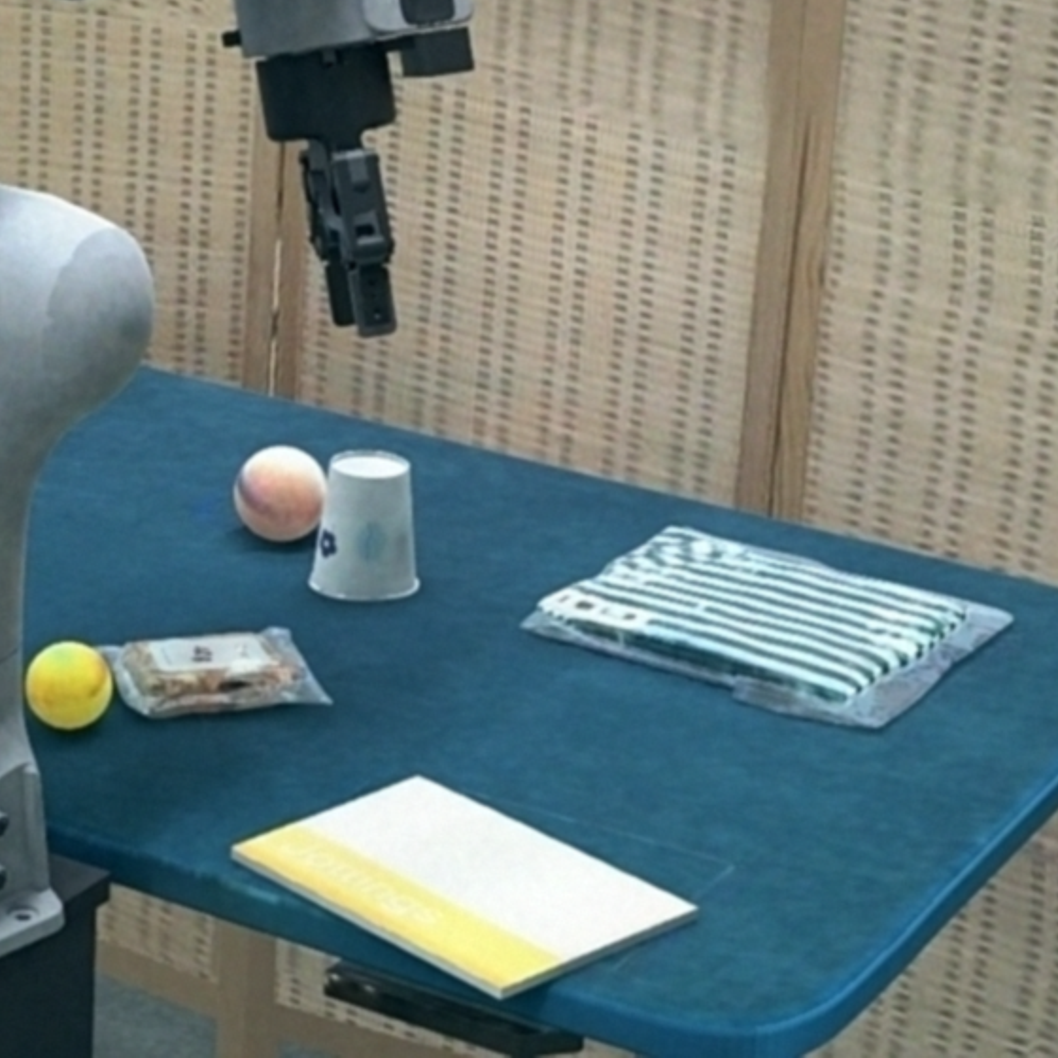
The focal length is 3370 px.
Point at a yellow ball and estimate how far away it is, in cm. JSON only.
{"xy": [67, 690], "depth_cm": 197.7}
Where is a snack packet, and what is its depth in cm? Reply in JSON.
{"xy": [138, 679], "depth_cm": 203.1}
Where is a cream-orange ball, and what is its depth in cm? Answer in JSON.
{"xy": [273, 507], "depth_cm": 228.4}
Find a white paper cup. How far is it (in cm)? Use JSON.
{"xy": [375, 501], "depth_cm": 220.9}
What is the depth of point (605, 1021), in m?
1.74
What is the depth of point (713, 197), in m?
2.66
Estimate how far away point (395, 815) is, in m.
1.91
